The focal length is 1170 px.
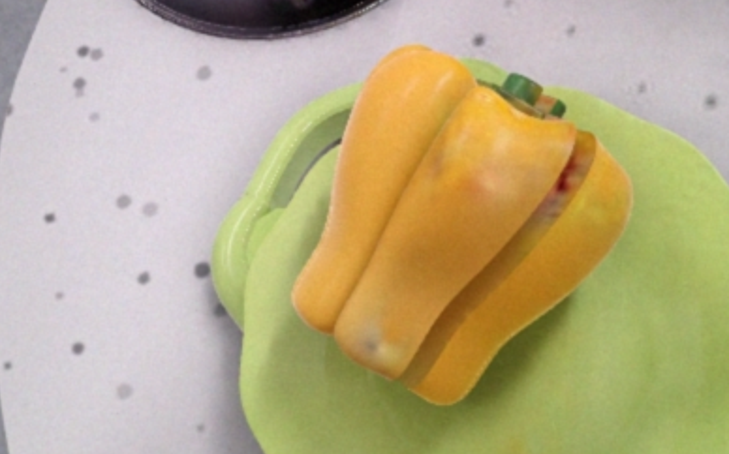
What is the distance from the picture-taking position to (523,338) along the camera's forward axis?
0.691 ft

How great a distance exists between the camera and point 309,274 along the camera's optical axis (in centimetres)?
18.9

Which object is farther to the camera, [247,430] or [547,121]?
[247,430]

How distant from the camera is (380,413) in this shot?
20.8cm

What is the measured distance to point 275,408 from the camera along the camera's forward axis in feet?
0.674

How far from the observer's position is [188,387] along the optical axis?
0.229 m

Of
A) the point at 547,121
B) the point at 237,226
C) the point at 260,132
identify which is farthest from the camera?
the point at 260,132

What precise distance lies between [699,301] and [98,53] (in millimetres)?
140

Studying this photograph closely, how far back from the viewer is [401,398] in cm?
20.9

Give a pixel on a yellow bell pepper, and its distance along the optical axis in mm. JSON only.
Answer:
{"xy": [493, 152], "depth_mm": 170}

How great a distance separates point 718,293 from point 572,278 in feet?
0.129

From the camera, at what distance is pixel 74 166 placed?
0.250 m

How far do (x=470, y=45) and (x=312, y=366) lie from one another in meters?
0.082

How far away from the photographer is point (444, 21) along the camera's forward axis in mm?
252

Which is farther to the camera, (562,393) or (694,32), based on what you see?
(694,32)

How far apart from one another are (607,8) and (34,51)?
0.127 metres

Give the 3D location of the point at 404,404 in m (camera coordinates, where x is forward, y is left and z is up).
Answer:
(0.209, -0.007, -0.032)

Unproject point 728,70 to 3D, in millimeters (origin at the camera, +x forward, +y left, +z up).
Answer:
(240, -74, 32)
